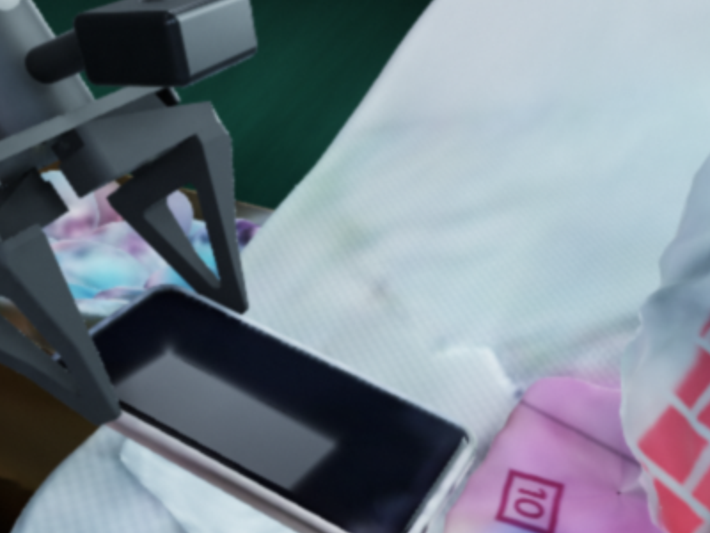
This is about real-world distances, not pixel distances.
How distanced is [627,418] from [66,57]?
0.24 meters

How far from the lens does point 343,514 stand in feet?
1.03

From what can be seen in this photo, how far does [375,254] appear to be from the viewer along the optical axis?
61.9cm

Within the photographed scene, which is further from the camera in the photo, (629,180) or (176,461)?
(629,180)

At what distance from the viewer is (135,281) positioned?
902mm

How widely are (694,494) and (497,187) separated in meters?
0.40

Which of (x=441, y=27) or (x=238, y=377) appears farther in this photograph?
(x=441, y=27)

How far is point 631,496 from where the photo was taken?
0.44 meters

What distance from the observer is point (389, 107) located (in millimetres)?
784

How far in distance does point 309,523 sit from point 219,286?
0.13m

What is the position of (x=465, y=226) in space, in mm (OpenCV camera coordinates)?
(80, -29, 658)

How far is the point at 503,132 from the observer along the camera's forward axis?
77.3cm

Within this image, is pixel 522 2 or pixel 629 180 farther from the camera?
pixel 522 2

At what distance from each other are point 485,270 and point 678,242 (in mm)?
264

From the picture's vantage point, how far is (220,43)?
0.29 metres

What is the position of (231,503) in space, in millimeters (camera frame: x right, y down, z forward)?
(-60, 115, 442)

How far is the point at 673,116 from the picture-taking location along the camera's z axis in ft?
2.74

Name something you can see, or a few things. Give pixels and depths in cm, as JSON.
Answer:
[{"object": "black smartphone", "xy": [325, 471], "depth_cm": 32.9}]
